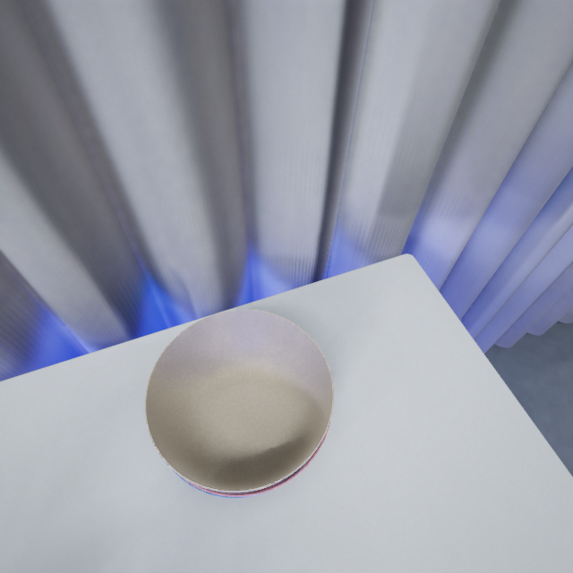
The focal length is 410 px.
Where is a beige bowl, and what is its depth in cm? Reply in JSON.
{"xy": [274, 406], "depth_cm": 38.1}
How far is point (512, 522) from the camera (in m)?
0.364
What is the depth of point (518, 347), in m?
1.314
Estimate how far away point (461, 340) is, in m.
0.468
